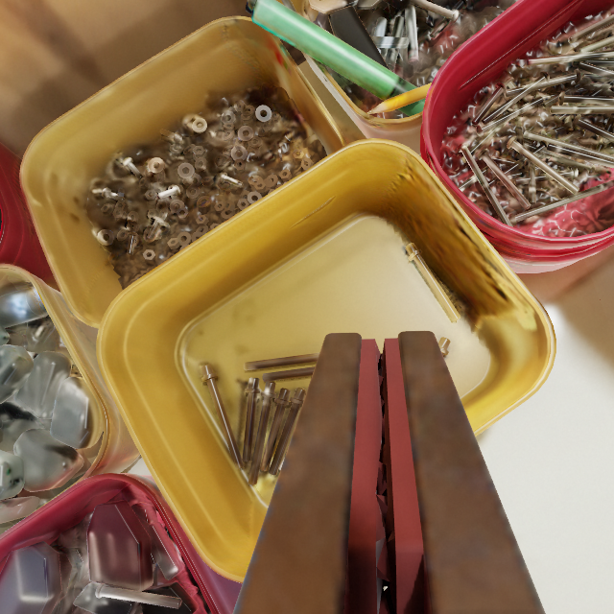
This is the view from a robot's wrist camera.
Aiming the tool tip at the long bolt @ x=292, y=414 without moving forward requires 5.0 cm left and 11.8 cm down.
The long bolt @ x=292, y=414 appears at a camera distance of 28.6 cm.
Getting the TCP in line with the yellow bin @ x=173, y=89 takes 14.9 cm left and 7.4 cm up.
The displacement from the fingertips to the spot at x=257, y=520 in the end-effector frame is 6.6 cm left, 16.6 cm down and 15.0 cm forward.
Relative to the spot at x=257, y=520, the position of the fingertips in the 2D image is higher.
